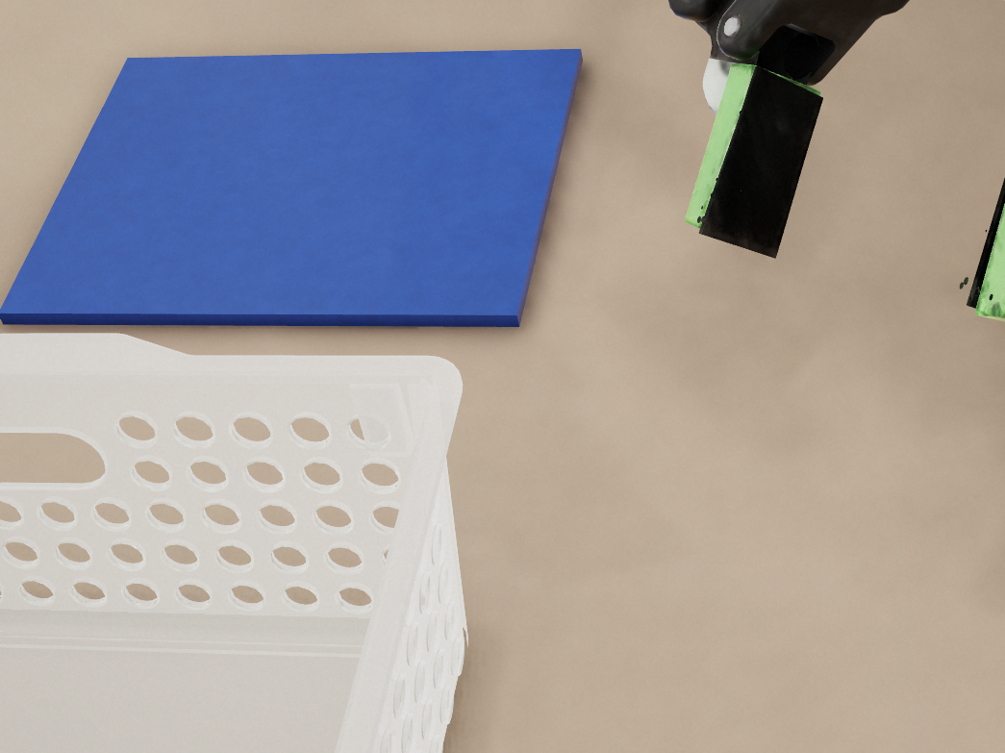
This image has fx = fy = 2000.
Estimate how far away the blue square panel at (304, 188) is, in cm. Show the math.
Physical size ≈ 13.9 cm
Endpoints: (61, 188), (551, 188)
Size in the image = 551 − 61 = 490 px
Depth = focal length × physical size ÷ size in the image = 2000 × 13.9 ÷ 490 = 56.7 cm
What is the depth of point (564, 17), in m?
0.595
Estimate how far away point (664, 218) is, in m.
0.523
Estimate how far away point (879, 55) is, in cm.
56.3
